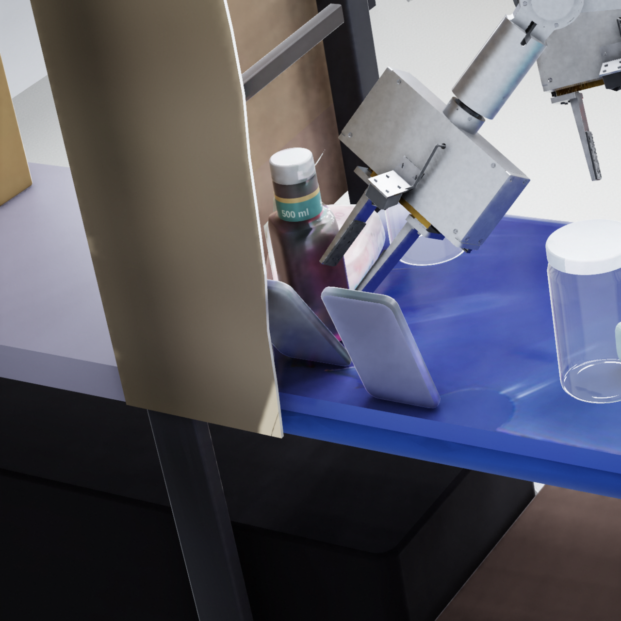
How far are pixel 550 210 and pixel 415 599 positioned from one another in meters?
1.802

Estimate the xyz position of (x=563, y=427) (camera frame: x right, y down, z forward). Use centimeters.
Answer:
(22.7, 10.5, 188.8)

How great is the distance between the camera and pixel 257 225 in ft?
6.176

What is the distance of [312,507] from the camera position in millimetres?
2233

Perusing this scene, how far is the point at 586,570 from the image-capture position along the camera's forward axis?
2.194 metres

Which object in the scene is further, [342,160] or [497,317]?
[342,160]

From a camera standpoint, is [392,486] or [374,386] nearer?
[374,386]

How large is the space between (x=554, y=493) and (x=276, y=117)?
1.692ft

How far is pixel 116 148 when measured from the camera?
1.931 m

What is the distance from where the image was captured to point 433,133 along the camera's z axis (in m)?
1.910

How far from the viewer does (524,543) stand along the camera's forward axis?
7.393 ft

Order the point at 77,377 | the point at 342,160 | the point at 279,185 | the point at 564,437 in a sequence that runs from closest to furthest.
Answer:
the point at 564,437 < the point at 279,185 < the point at 77,377 < the point at 342,160

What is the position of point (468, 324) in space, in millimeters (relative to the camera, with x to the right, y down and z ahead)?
(156, 14, 2076)

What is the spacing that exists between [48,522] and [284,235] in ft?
1.847

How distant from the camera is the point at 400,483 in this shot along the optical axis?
224.7 centimetres

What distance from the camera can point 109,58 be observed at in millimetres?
1879

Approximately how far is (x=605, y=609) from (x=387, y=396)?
35.7cm
